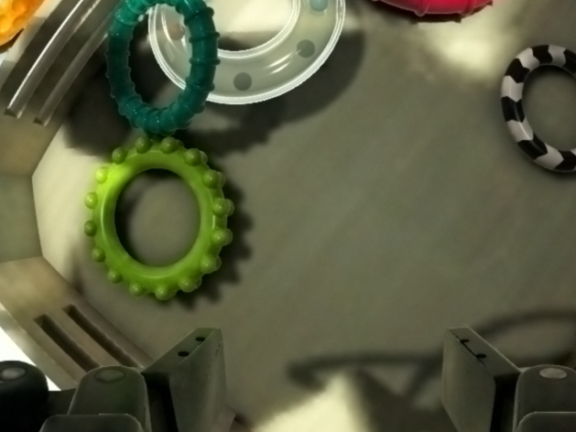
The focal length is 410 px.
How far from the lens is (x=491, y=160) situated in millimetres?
158

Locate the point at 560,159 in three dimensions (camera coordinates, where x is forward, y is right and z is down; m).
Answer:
(0.146, 0.116, -0.025)

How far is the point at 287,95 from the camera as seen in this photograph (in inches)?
6.54

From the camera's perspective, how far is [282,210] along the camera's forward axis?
0.548 ft

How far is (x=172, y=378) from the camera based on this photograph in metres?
0.069

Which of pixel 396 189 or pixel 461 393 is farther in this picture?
pixel 396 189

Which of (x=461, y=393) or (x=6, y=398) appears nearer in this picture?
(x=6, y=398)

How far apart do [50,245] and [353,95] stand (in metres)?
0.158

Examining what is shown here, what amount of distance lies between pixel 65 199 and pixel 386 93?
0.509 feet

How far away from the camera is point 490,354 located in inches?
2.85

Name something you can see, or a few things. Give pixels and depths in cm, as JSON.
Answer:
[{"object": "clear ring", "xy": [317, 26], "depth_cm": 14.2}, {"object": "teal green ring", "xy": [190, 106], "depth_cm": 14.3}, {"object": "lime green ring", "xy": [209, 236], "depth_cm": 15.8}]

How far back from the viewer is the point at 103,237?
16.2cm

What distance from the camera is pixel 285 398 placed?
0.168 metres

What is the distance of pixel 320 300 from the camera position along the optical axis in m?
0.166

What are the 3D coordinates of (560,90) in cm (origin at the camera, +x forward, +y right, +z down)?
(15.4, 12.6, -6.0)

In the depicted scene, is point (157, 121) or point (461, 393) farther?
point (157, 121)

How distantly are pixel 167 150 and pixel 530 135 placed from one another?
0.150 meters

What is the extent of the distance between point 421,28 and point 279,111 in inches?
2.87
